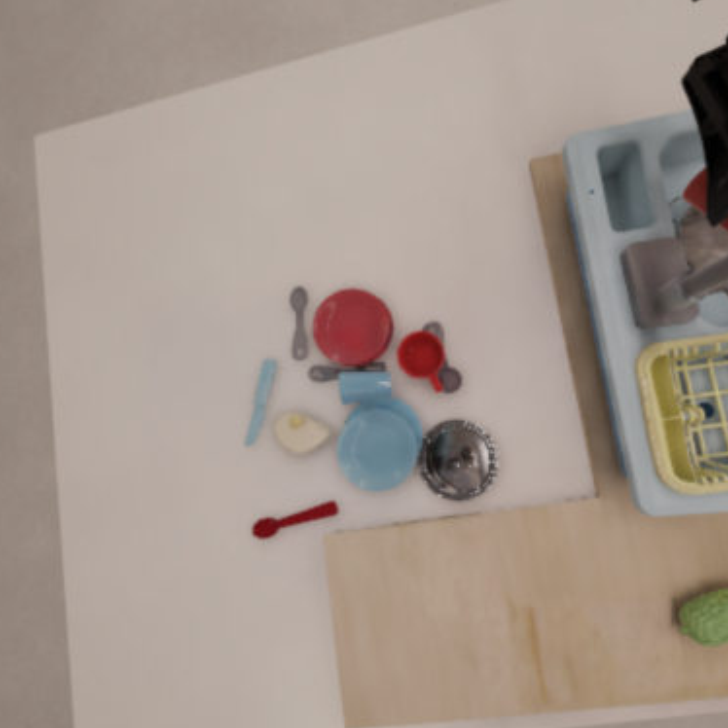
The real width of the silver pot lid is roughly 0.097 metres.
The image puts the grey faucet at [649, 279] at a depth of 0.390 metres.
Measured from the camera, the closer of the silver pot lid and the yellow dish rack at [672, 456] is the yellow dish rack.
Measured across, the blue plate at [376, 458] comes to 0.100 metres.
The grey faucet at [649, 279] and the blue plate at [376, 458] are 0.346 metres apart.
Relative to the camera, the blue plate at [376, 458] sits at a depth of 0.507 metres.
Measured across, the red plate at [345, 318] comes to 0.099 metres.
